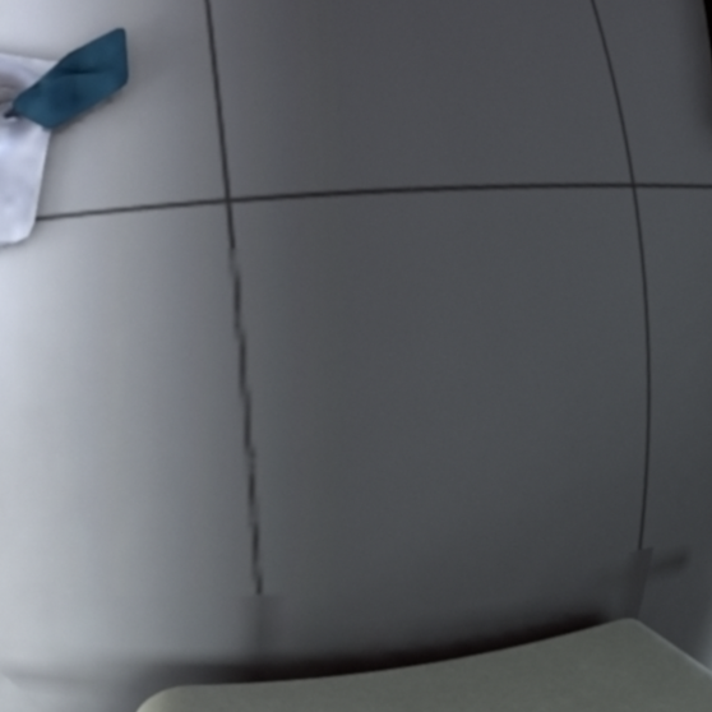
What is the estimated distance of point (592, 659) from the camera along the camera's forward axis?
1.559 feet

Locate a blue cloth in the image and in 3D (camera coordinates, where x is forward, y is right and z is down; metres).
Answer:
(79, 66), at (0.409, -0.207, -0.229)

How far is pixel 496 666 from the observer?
0.48 meters

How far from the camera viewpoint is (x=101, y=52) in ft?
1.33

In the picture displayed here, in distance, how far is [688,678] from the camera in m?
0.42

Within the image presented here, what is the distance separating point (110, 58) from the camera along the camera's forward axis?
407 millimetres

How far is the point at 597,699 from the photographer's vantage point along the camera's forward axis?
41.5cm

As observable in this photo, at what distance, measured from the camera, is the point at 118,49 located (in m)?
0.41
